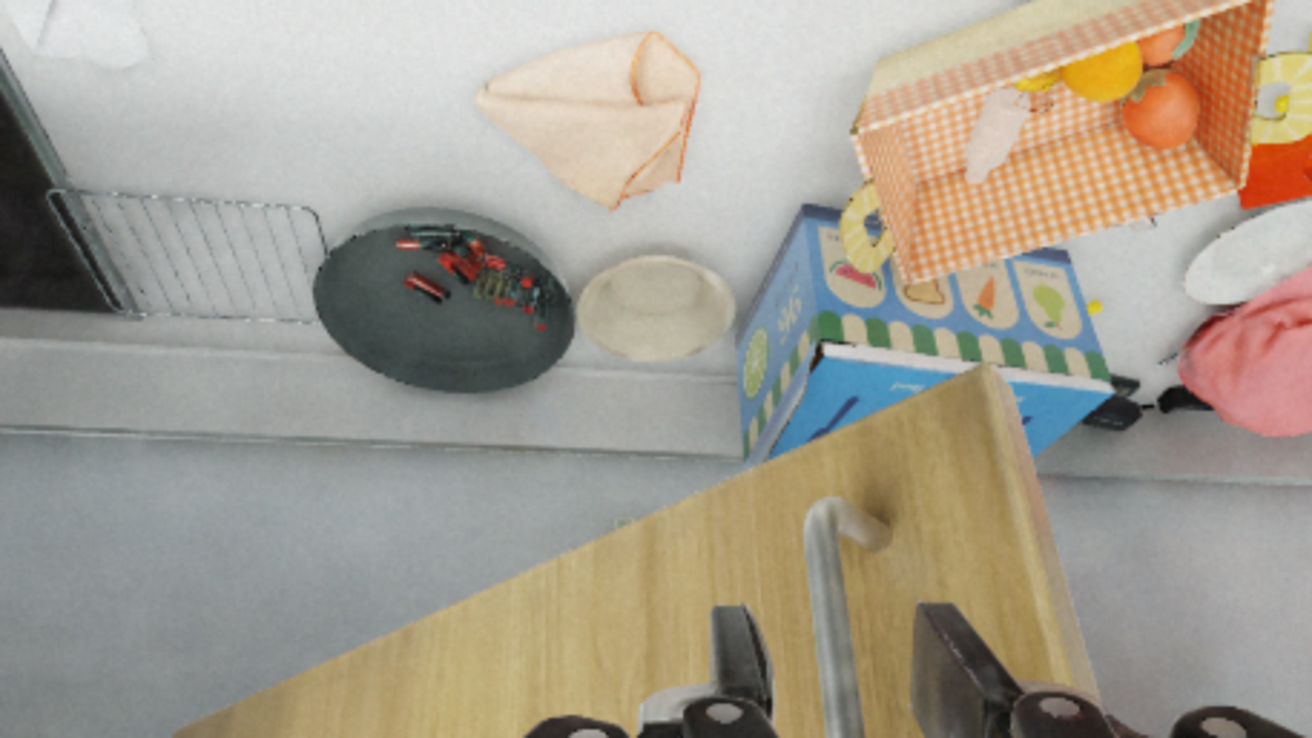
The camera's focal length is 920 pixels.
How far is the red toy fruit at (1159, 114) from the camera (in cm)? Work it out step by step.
Actual size: about 5.8 cm
Edge pixels: (1159, 68), (1159, 148)
Size in the image = 148 - 68 = 80 px
Depth = focal length * actual size / size in the image = 920 * 5.8 / 80 = 66.7 cm
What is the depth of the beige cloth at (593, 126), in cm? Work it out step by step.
Actual size: about 15.5 cm
Edge pixels: (529, 152), (699, 84)
Size in the image = sqrt((699 - 529)^2 + (152 - 84)^2) = 183 px
Depth = focal length * actual size / size in the image = 920 * 15.5 / 183 = 77.9 cm
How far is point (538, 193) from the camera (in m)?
0.825
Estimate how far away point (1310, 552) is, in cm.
106.8
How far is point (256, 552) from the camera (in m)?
0.904
